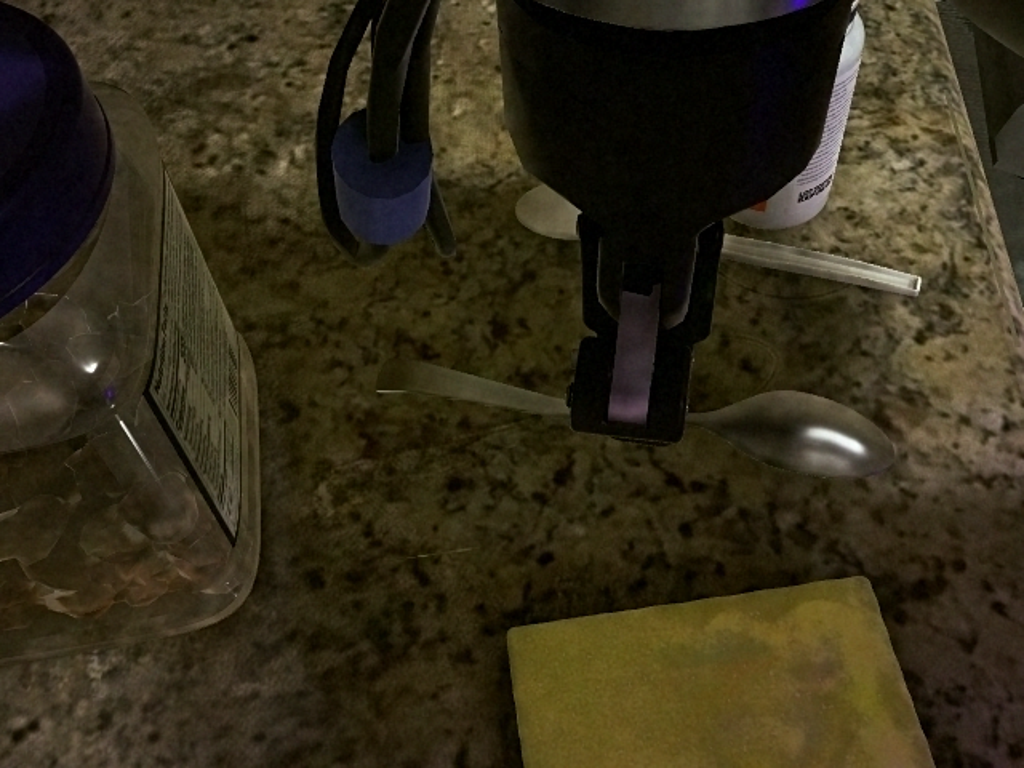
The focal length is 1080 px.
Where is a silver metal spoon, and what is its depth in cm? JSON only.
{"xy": [831, 453], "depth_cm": 33.6}
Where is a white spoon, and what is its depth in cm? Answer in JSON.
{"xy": [791, 261], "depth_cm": 43.6}
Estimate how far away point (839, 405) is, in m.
0.347
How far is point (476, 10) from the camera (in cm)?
55.4
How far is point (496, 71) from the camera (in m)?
0.524
